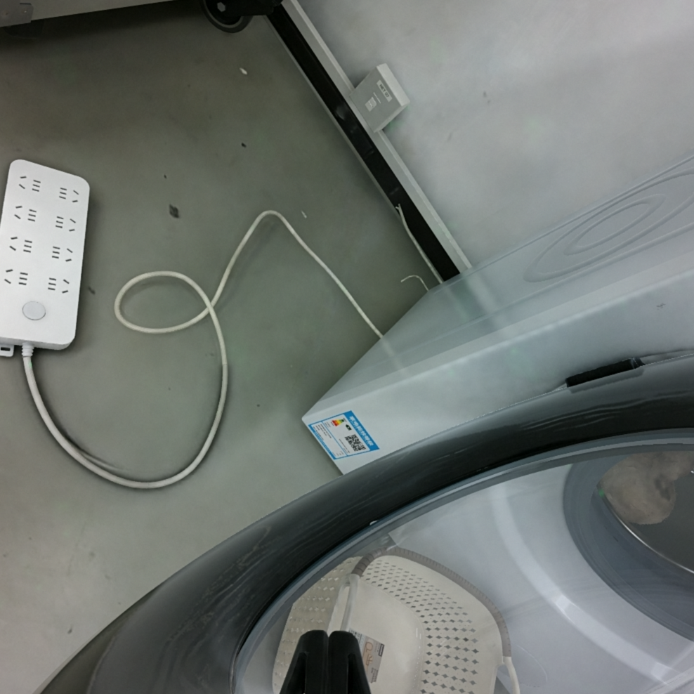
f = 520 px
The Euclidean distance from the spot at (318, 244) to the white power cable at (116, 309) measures 390 millimeters.
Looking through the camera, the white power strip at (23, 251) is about 609 millimeters away.
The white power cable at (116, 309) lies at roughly 673 millimeters from the camera.
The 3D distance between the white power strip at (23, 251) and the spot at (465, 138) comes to 747 millimeters.
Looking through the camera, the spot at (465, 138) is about 963 millimeters away.
